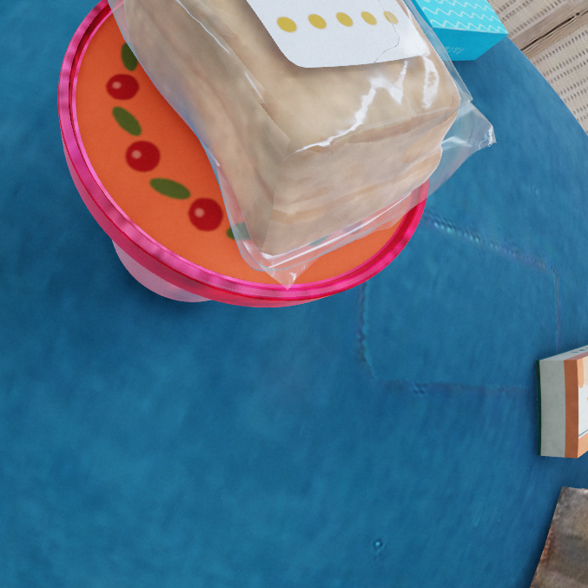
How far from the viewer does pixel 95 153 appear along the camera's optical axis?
0.089 m

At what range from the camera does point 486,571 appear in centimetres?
29.0

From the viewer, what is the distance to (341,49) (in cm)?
7.5

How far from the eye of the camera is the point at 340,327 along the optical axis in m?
0.251

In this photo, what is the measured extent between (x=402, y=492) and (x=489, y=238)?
0.209 metres

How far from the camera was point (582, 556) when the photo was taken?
28.8 cm

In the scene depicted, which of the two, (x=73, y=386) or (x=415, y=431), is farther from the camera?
(x=415, y=431)

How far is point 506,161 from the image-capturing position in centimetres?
36.1

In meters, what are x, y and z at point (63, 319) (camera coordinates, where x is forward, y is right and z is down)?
(0.184, -0.110, 0.012)

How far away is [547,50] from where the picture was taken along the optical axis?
33.21 inches

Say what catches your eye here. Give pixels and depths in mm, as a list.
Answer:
- wrapped pastry (370,128): 76 mm

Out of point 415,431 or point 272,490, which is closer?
point 272,490

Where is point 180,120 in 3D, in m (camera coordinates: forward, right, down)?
(0.099, -0.028, -0.044)

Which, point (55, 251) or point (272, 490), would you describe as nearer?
point (55, 251)

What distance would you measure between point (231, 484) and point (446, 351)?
0.565ft

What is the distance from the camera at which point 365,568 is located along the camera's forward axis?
0.781ft

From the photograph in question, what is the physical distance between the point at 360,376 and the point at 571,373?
20.1 centimetres

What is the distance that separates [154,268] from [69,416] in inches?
5.03
